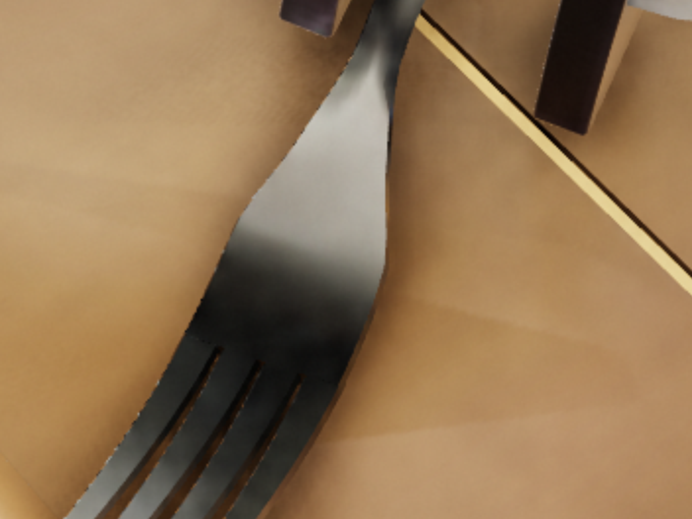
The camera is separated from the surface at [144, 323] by 470 millimetres.
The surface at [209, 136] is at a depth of 487 millimetres.
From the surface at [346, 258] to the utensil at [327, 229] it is 4 millimetres.
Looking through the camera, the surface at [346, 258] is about 472 millimetres away.
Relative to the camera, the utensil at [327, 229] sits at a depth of 473 millimetres.
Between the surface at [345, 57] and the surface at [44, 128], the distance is 39 millimetres.
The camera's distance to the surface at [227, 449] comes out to 454 millimetres.
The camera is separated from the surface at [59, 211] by 479 millimetres.
